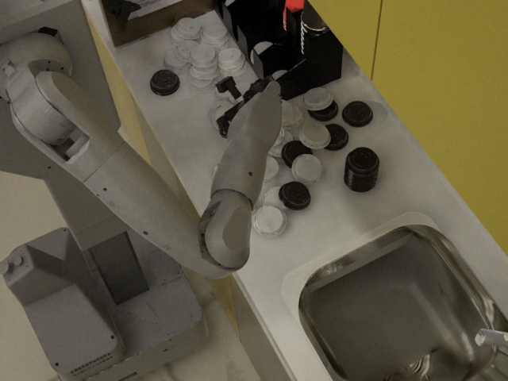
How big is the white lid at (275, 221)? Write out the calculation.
Actual size ≈ 8.5 cm
Edge pixels: (253, 221), (287, 221)
Size in the image = 287 - 253 = 34 px
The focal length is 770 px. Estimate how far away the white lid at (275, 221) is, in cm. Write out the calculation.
Depth = focal length · actual size / size in the image = 770 · 8.5 / 34 = 192.5 cm
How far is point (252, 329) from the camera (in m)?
2.176
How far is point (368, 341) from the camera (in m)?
1.969
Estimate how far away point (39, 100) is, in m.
1.394
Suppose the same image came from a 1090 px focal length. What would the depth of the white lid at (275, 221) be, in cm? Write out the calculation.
Depth = focal length · actual size / size in the image = 1090 · 8.5 / 34 = 272.5 cm
